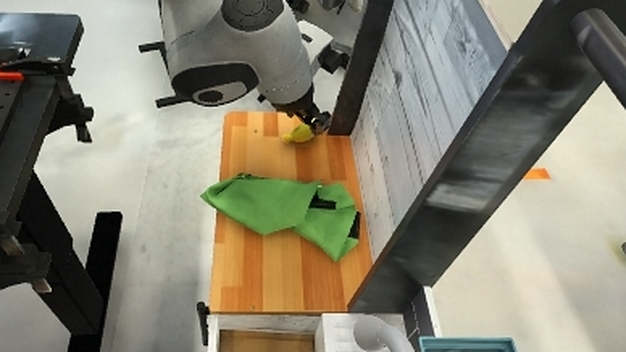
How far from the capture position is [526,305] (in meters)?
1.357

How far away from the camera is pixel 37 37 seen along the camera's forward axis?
68.9cm

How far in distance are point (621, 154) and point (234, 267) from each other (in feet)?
5.490

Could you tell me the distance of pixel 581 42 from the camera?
0.904 feet

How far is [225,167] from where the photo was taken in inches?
31.25

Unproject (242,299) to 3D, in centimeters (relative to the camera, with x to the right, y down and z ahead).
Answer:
(-10.4, 17.6, 66.0)

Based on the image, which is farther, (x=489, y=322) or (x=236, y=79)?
(x=489, y=322)

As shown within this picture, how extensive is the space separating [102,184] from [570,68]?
1.374 meters

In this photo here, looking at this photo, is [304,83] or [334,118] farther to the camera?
[334,118]

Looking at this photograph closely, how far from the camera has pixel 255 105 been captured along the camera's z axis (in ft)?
5.534

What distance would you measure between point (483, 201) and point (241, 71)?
0.988 feet

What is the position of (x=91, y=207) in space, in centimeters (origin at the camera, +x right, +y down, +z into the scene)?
(-68.4, 9.7, 134.1)

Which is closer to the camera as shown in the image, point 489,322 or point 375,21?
point 375,21

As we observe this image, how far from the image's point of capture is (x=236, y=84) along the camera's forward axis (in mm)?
545

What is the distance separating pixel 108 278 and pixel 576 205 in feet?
4.838

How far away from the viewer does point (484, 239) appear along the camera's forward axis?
146.9cm

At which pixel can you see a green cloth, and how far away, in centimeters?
(244,202), 73.0 centimeters

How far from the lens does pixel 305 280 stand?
69.2 cm
